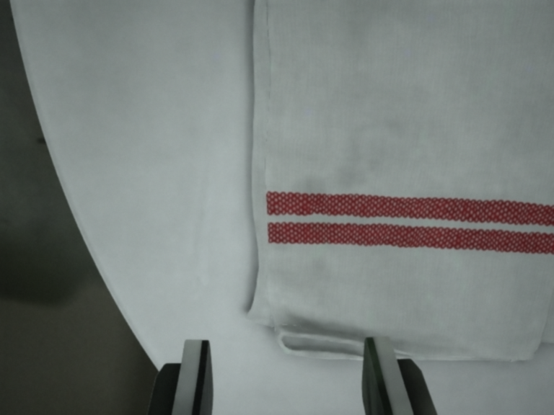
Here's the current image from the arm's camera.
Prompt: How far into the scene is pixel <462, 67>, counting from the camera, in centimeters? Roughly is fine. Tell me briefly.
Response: The range from the camera to pixel <462, 67> is 26 cm.

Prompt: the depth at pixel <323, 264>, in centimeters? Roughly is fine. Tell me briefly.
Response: Pixel <323, 264> is at a depth of 30 cm.

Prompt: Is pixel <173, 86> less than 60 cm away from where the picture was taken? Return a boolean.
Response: True

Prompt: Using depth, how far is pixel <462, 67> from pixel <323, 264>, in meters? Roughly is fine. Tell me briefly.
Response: distance from pixel <462, 67> to pixel <323, 264> is roughly 0.11 m

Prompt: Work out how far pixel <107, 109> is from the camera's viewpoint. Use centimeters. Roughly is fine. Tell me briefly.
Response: Pixel <107, 109> sits 27 cm from the camera.

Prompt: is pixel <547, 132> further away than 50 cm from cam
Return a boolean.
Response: False

